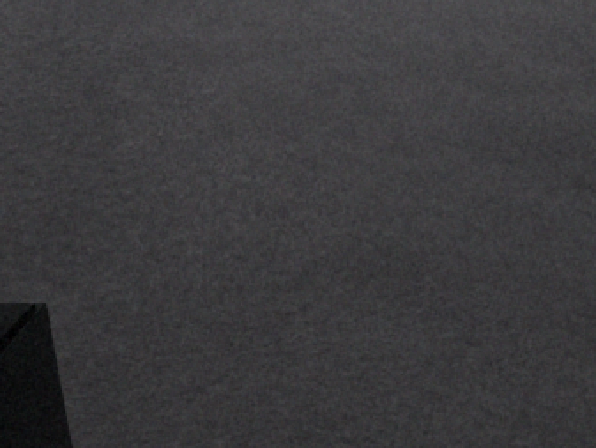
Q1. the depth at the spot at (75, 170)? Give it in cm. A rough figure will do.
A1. Roughly 33 centimetres

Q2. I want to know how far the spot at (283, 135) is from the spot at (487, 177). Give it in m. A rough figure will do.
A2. Roughly 0.08 metres

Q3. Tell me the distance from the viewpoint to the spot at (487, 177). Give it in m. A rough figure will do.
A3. Roughly 0.32 metres

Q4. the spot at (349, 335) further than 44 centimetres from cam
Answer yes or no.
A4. No

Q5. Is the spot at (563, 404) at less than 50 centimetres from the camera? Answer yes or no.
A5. Yes

